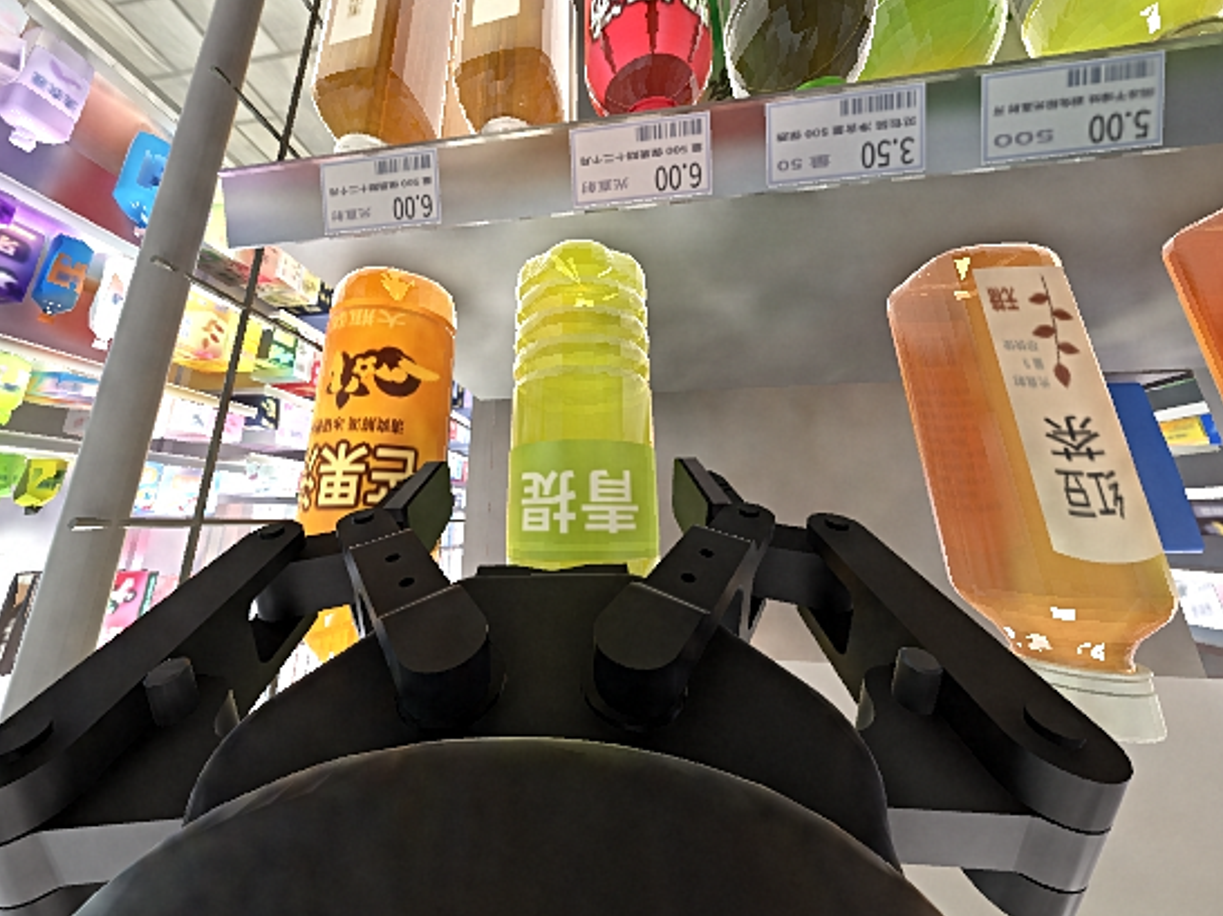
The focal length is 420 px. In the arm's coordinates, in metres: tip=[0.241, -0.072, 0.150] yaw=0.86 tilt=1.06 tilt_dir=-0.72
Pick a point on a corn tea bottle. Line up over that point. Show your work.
Corn tea bottle: at (505, 30)
Where the gripper would land: (563, 229)
Error right in the image ≈ -0.028 m
Error up in the image ≈ 0.011 m
Image right, in the arm's axes = (cos(yaw), sin(yaw)) = (cos(0.86), sin(0.86)) = (0.652, 0.758)
Image up, in the arm's axes = (-sin(yaw), cos(yaw)) = (-0.758, 0.652)
Move = error right · image right + error up · image up = -0.028 · (0.652, 0.758) + 0.011 · (-0.758, 0.652) = (-0.027, -0.014) m
Goal = tip + move = (0.241, -0.072) + (-0.027, -0.014) = (0.214, -0.086) m
Length of the move = √((-0.027)² + (-0.014)²) = 0.030 m
Lined up before moving (within 0.02 m)? 0.030 ≥ 0.02, so no
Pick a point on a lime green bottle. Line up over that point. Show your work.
Lime green bottle: at (581, 310)
Where the gripper would land: (563, 229)
Error right in the image ≈ 0.008 m
Error up in the image ≈ -0.001 m
Image right, in the arm's axes = (cos(yaw), sin(yaw)) = (cos(0.86), sin(0.86)) = (0.652, 0.758)
Image up, in the arm's axes = (-sin(yaw), cos(yaw)) = (-0.758, 0.652)
Move = error right · image right + error up · image up = 0.008 · (0.652, 0.758) + (-0.001) · (-0.758, 0.652) = (0.006, 0.005) m
Goal = tip + move = (0.241, -0.072) + (0.006, 0.005) = (0.247, -0.067) m
Length of the move = √(0.006² + 0.005²) = 0.008 m
Lined up before moving (within 0.02 m)? 0.008 < 0.02, so yes
